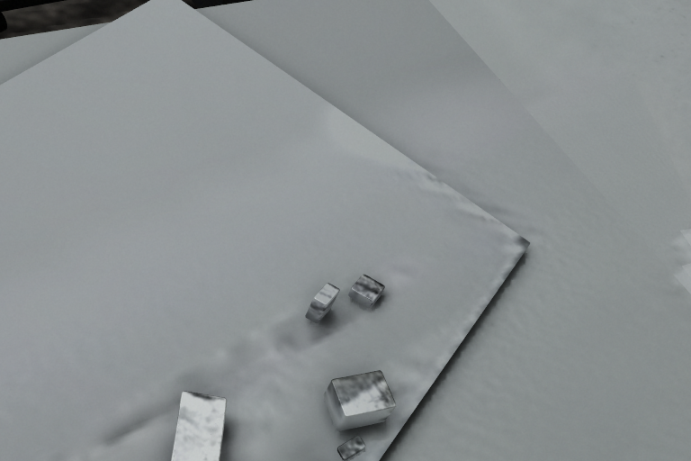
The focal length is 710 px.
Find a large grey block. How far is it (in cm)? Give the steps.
Position in the image: (204, 436)
Edge pixels: (172, 446), (220, 454)
Span in pixels = √((220 − 172)² + (454 − 446)²) = 49 px
True span ≈ 2.0 cm
Distance = focal length × true span / span in pixels = 710 × 2.0 / 49 = 29.0 cm
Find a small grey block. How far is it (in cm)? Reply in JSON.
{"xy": [369, 289], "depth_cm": 37.5}
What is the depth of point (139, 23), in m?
0.468
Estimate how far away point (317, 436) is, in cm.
33.1
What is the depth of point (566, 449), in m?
0.363
